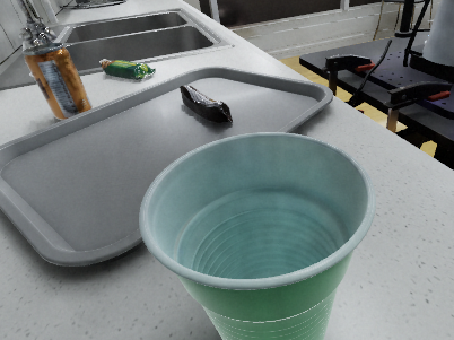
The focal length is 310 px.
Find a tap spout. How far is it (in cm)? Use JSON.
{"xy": [27, 14], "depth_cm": 90.5}
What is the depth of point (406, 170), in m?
0.321
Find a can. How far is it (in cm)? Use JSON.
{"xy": [55, 79], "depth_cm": 45.1}
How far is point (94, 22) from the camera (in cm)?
128.6
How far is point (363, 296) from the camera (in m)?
0.212
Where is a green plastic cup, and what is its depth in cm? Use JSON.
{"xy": [267, 217], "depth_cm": 18.4}
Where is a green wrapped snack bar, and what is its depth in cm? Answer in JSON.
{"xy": [128, 68], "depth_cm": 62.1}
